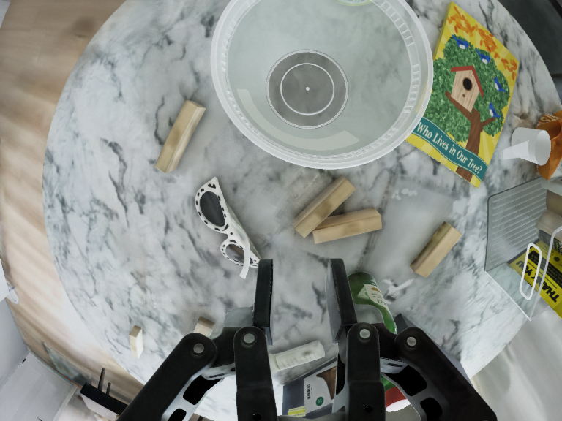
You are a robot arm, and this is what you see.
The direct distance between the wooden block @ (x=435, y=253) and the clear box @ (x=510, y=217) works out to 114 millimeters.
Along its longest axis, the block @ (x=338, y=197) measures 72 millimeters.
